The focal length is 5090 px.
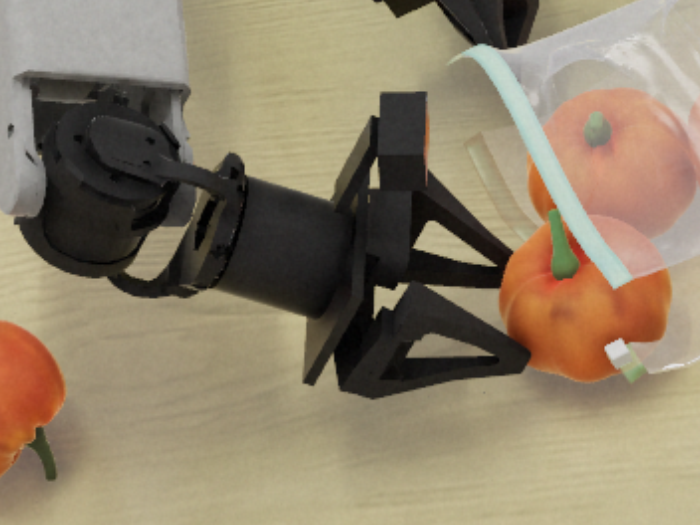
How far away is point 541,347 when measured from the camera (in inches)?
95.81

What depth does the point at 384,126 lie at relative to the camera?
2.376 metres

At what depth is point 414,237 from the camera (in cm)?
247.4

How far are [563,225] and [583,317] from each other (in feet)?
0.177

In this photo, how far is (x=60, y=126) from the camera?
94.21 inches

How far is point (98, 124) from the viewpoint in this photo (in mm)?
2392

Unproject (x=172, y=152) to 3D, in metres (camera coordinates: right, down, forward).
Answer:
(-0.084, -0.052, 2.409)

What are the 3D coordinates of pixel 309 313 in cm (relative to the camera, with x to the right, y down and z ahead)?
(-1.9, 2.4, 243.2)

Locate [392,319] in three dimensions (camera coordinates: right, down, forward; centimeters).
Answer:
(2.0, 2.7, 241.4)

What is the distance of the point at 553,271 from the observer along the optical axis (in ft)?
7.977

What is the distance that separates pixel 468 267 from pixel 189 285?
151 mm

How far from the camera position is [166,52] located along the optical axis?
2.433 m

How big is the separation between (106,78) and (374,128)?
13.3cm

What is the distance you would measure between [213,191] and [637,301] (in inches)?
8.23

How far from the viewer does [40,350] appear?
249.6 cm

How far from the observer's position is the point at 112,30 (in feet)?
7.953

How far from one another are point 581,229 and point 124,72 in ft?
0.757

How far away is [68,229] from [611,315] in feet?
0.854
